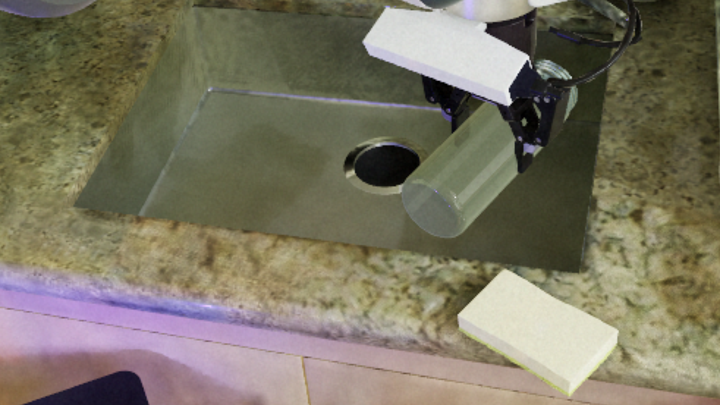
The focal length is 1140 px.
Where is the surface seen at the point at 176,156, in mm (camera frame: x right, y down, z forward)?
(-232, -59, 1429)

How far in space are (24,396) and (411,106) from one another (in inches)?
23.50

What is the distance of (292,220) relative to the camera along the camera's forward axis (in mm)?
1334

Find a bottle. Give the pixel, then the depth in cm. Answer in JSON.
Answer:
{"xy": [484, 141], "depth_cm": 101.9}

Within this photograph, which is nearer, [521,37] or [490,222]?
[521,37]

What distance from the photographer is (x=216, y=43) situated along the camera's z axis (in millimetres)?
1464

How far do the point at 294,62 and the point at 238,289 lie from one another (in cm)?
48.5

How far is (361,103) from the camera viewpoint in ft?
4.84

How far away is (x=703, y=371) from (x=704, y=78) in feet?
1.28

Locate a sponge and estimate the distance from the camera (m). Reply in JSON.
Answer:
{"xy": [566, 347], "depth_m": 0.949}

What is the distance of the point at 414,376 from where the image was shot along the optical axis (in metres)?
1.10

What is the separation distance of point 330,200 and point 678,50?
423mm

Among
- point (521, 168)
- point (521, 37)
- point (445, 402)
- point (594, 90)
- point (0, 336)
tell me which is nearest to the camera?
point (521, 37)

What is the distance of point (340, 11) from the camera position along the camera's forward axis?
4.545 feet

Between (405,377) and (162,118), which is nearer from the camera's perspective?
(405,377)

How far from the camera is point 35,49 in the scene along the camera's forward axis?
4.447ft

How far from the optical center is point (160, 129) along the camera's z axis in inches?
54.41

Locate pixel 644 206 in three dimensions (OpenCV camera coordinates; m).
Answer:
(0.267, 0.003, 1.092)

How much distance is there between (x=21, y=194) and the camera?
45.89 inches
